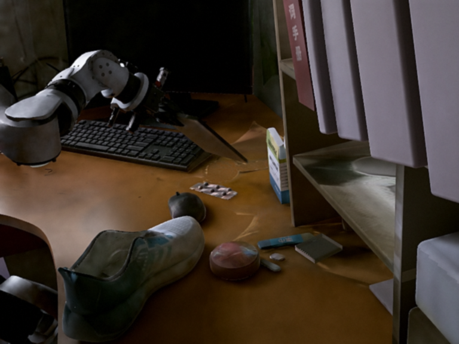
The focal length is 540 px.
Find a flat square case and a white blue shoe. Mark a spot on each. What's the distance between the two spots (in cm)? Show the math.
Flat square case: pixel (317, 243), depth ≈ 84.1 cm
White blue shoe: pixel (124, 260), depth ≈ 80.1 cm
Offset in the image plane ≈ 29.3 cm
Depth offset = 84.1 - 80.1 = 4.0 cm
Straight-line distance = sqrt(offset in the image plane^2 + depth offset^2) = sqrt(29.3^2 + 4.0^2) = 29.6 cm
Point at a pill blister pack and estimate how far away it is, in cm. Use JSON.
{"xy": [219, 189], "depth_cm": 106.0}
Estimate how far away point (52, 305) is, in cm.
97.3
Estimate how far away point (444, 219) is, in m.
0.550
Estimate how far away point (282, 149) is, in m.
1.002
